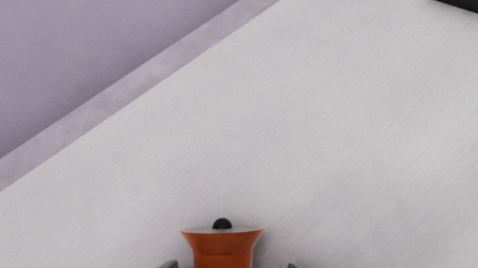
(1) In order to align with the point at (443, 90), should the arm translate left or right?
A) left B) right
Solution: B)
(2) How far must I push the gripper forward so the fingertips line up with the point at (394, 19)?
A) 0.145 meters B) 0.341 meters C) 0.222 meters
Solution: A)
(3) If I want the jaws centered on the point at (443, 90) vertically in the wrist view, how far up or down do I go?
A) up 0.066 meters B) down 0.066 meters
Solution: A)
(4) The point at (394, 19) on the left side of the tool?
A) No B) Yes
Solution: A)
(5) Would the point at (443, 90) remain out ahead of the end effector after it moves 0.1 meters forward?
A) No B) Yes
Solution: A)
